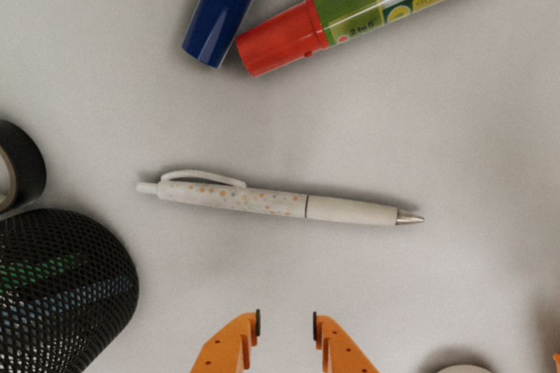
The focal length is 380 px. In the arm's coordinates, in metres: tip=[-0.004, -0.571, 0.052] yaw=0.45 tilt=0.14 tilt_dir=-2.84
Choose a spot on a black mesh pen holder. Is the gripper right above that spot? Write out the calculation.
Black mesh pen holder: pixel (92, 239)
Where the gripper would land: (302, 252)
Offset right in the picture ≈ -0.106 m
Offset up in the picture ≈ 0.009 m
Picture right, in the arm's axes = (cos(yaw), sin(yaw)) = (cos(0.45), sin(0.45)) = (0.900, 0.435)
Picture up, in the arm's axes = (-sin(yaw), cos(yaw)) = (-0.435, 0.900)
Move = offset right * picture right + offset up * picture up = -0.106 * (0.900, 0.435) + 0.009 * (-0.435, 0.900) = (-0.099, -0.038) m
Goal = tip + move = (-0.004, -0.571) + (-0.099, -0.038) = (-0.103, -0.609) m
Distance to move = sqrt((-0.099)^2 + (-0.038)^2) = 0.106 m
Lined up (within 0.02 m)? 0.106 >= 0.02, so no
